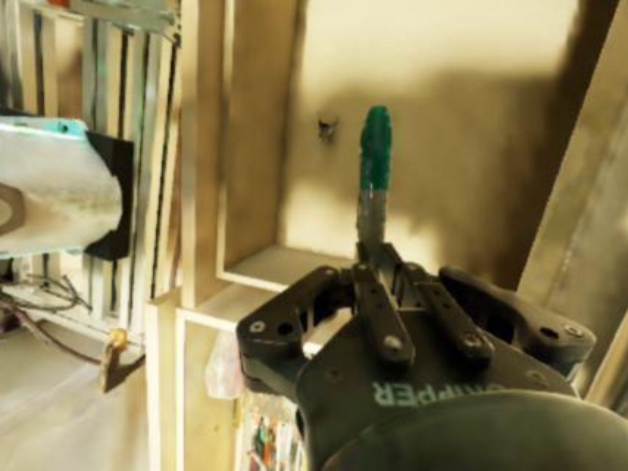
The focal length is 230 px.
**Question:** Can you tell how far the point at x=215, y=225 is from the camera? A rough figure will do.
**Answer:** About 28 centimetres

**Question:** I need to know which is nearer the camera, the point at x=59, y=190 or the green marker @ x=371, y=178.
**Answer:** The green marker @ x=371, y=178

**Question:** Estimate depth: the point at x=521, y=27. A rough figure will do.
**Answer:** About 27 centimetres

